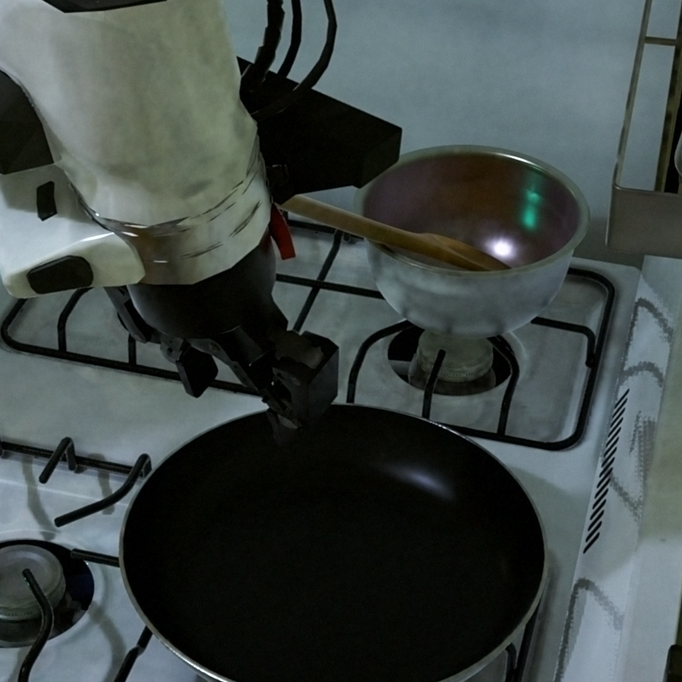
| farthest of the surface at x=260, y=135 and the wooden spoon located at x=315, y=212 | The wooden spoon located at x=315, y=212. |
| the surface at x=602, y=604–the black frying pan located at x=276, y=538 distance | 9 inches. |
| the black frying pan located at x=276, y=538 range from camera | 44 inches. |
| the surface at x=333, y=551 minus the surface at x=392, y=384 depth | -9 inches. |
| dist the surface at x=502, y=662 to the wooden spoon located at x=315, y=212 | 13 inches. |
